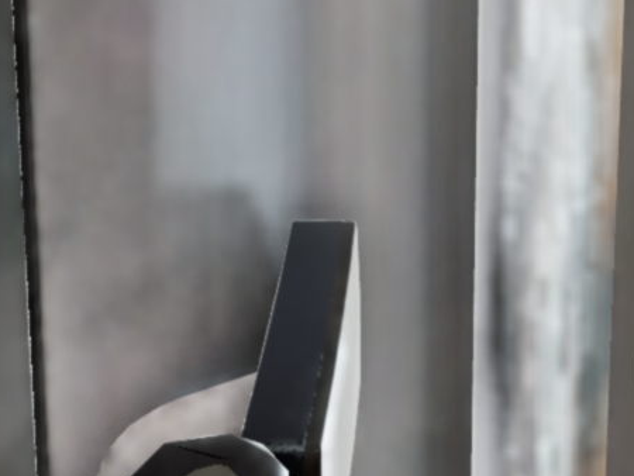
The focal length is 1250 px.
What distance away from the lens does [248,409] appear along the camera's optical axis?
103 mm

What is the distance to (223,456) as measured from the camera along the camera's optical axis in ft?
0.31

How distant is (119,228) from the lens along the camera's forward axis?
125 millimetres

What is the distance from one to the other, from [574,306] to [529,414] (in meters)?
0.01

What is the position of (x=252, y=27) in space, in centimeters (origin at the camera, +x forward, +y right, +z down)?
(12.9, -0.7, -2.2)

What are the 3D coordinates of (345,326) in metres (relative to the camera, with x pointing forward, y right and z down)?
(0.117, 0.003, 0.008)

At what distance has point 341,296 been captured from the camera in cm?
11.7

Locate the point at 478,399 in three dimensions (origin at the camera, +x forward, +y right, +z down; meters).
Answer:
(0.125, 0.016, 0.016)

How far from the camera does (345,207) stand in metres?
0.14

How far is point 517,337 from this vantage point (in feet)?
0.39

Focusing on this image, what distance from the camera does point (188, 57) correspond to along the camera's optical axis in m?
0.12

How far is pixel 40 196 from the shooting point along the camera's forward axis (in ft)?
0.39

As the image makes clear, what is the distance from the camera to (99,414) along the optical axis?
0.13 meters

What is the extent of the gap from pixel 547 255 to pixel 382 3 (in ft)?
0.13
